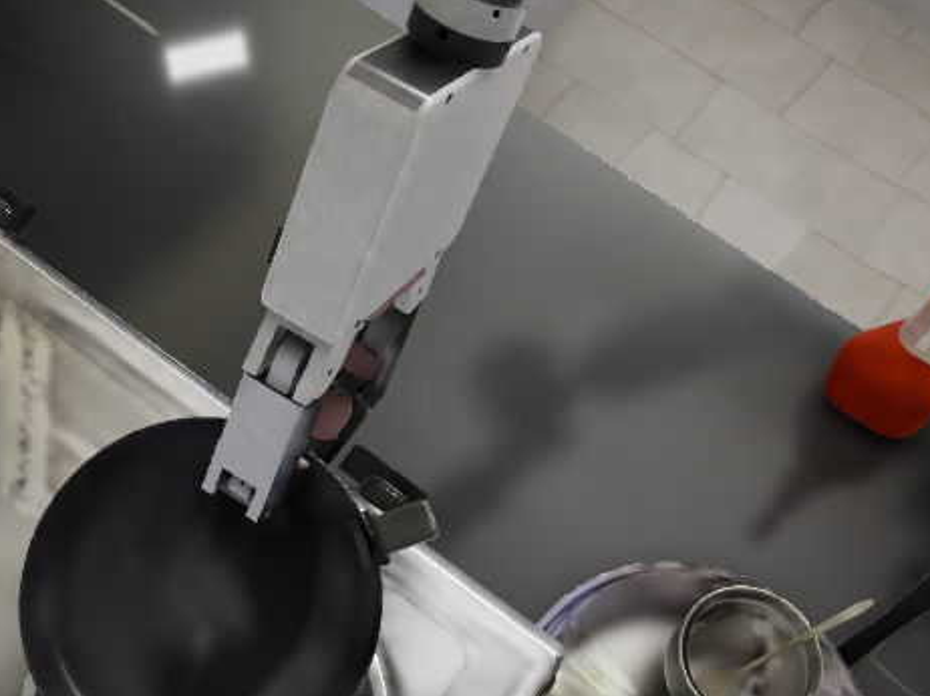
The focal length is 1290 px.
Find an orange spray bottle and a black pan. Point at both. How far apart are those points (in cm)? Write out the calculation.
Orange spray bottle: pixel (900, 401), depth ~ 96.6 cm
Black pan: pixel (139, 590), depth ~ 72.0 cm
Difference across the image ~ 53.6 cm
Depth difference = 96.6 - 72.0 = 24.6 cm
Total distance = sqrt(difference across the image**2 + depth difference**2) = sqrt(53.6**2 + 24.6**2) = 59.0 cm
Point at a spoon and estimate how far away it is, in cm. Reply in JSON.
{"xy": [723, 678], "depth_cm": 88.8}
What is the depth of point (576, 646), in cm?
92.0
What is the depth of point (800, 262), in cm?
206.7
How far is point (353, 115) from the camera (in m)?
0.522
